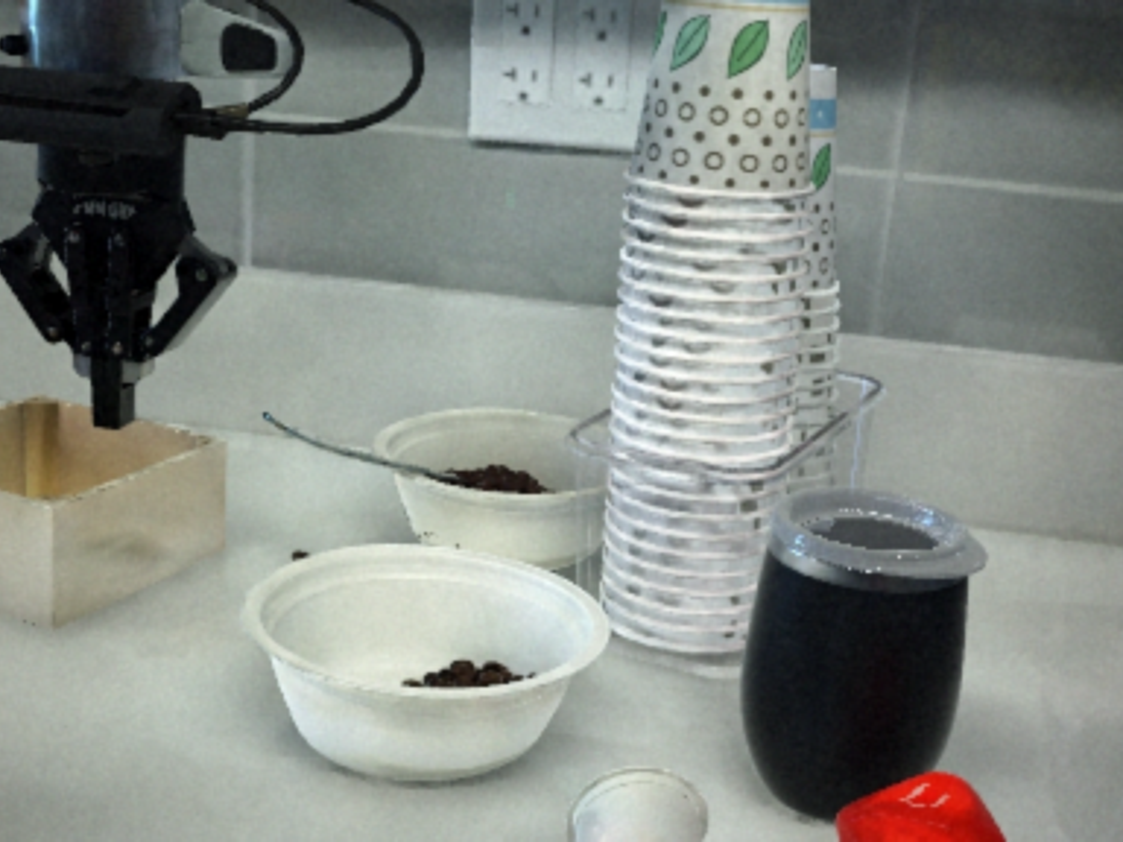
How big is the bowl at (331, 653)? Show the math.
Real size ≈ 12.7 cm
Opposite edges: (271, 662), (590, 662)
Apparent size = 590 − 271 = 319 px
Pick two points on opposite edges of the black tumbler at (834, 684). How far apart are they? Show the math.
Real size ≈ 8.5 cm
Opposite edges: (742, 663), (955, 712)
Apparent size = √((955 − 742)² + (712 − 663)²) = 219 px
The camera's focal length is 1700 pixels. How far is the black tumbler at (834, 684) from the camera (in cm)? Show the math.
Depth = focal length × real size ÷ apparent size = 1700 × 8.5 ÷ 219 = 66.0 cm
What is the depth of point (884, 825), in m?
0.594
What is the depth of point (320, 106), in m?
1.059
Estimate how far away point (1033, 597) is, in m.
0.929
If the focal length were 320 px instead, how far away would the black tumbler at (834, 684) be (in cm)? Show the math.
Depth = focal length × real size ÷ apparent size = 320 × 8.5 ÷ 219 = 12.4 cm
